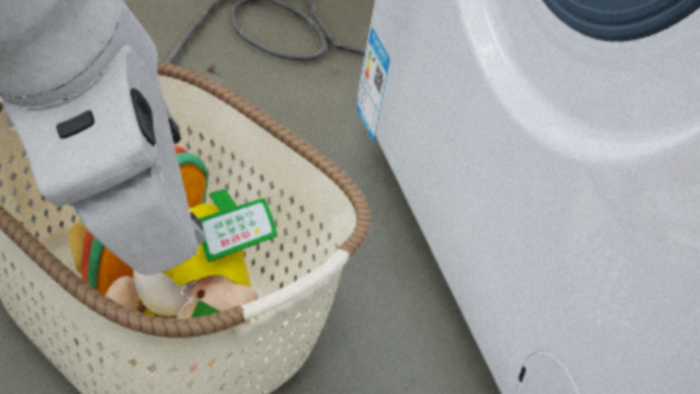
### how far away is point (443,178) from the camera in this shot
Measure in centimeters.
about 80.8 cm

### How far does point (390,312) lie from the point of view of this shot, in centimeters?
about 82.9 cm

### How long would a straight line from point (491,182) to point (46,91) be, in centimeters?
about 35.2 cm

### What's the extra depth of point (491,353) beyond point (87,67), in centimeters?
about 23.6 cm

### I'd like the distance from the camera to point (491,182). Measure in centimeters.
about 71.9 cm

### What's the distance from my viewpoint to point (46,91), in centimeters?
about 49.9 cm

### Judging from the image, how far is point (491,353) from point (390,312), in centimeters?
about 12.3 cm

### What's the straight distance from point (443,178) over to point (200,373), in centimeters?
about 29.5 cm

